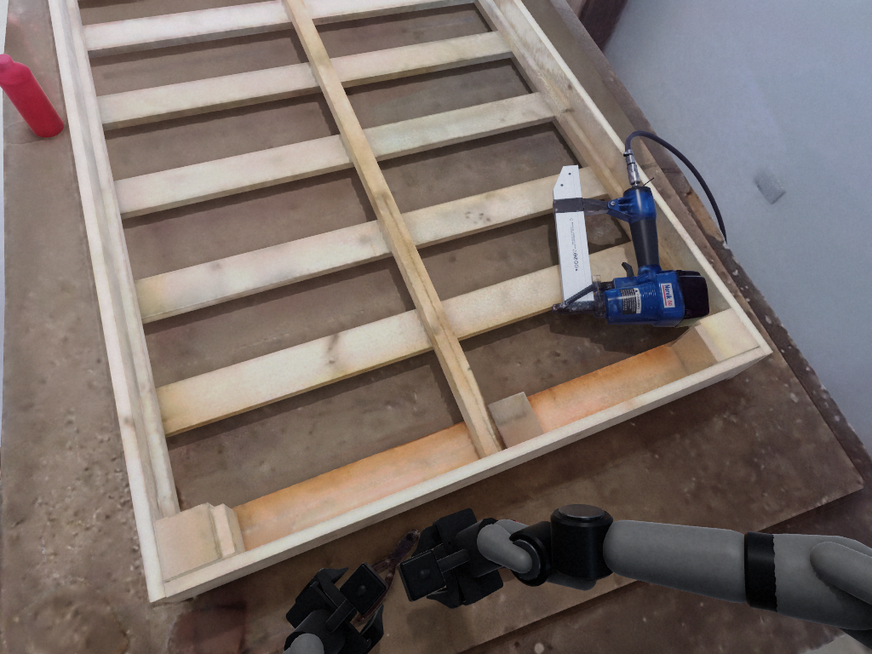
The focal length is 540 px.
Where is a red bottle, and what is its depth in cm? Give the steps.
Location: (25, 91)
Edges: (13, 105), (40, 86)
Size in pixels = √((40 − 13)² + (105 − 86)²) = 33 px
Real size ≈ 6.4 cm
Distance = focal length × real size / size in pixels = 540 × 6.4 / 33 = 104.7 cm
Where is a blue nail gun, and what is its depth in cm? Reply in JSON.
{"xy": [637, 205], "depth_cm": 106.1}
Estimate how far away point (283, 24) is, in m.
1.34
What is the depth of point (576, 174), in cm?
110.9
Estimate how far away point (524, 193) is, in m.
1.17
